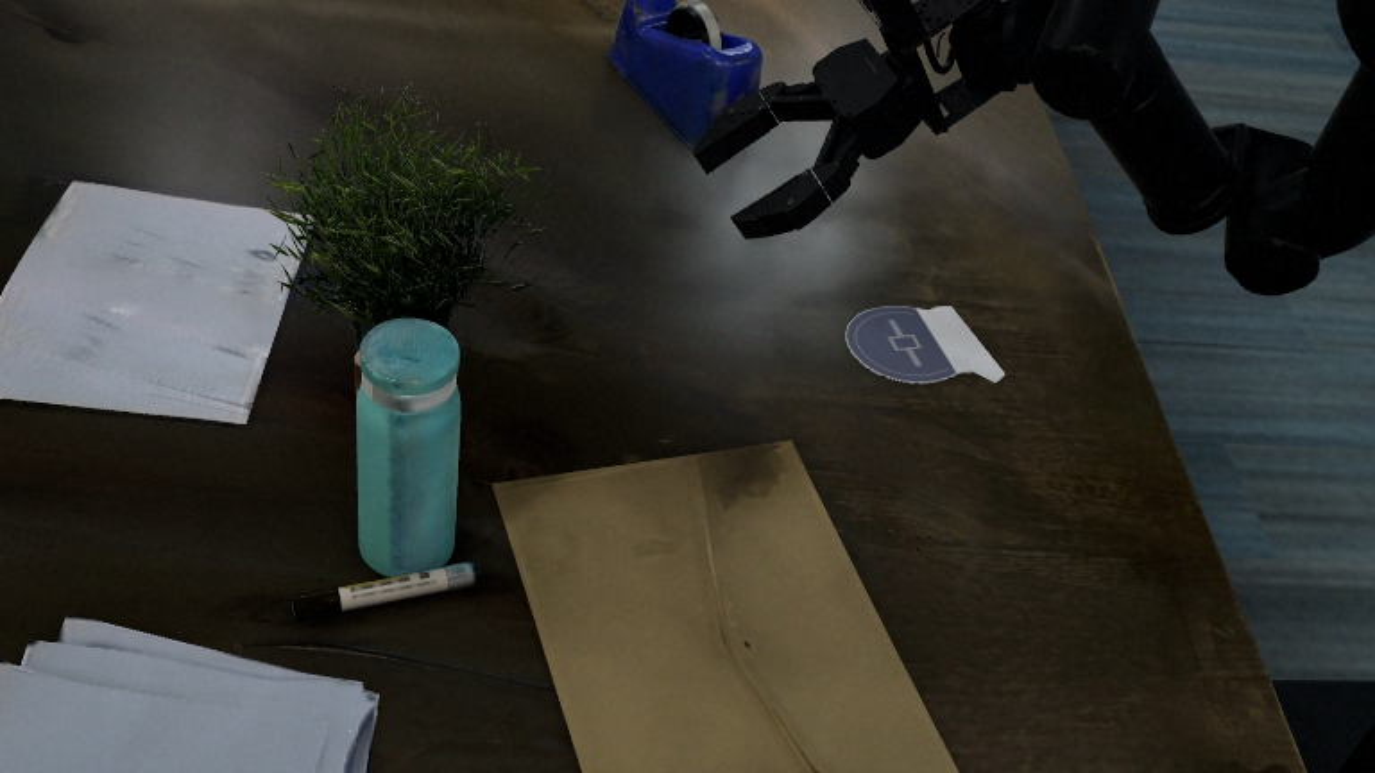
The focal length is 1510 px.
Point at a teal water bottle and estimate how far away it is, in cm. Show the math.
Location: (414, 521)
Endpoints: (358, 475), (457, 475)
Size in the image = 457 - 358 = 99 px
Real size ≈ 6.8 cm
Distance = focal length · real size / size in the image = 1510 · 6.8 / 99 = 103.7 cm
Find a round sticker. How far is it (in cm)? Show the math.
Location: (896, 346)
Endpoints: (847, 344), (980, 344)
Size in the image = 980 - 847 = 133 px
Real size ≈ 12.7 cm
Distance = focal length · real size / size in the image = 1510 · 12.7 / 133 = 144.2 cm
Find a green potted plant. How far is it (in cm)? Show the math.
Location: (423, 292)
Endpoints: (308, 157), (481, 284)
Size in the image = √((481 - 308)² + (284 - 157)²) = 215 px
Real size ≈ 16.1 cm
Distance = focal length · real size / size in the image = 1510 · 16.1 / 215 = 113.1 cm
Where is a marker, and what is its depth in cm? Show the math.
Location: (409, 582)
Endpoints: (291, 609), (447, 578)
Size in the image = √((447 - 291)² + (609 - 578)²) = 159 px
Real size ≈ 10.9 cm
Distance = focal length · real size / size in the image = 1510 · 10.9 / 159 = 103.5 cm
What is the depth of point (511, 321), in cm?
132.0
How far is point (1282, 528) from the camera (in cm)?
234.2
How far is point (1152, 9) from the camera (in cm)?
116.2
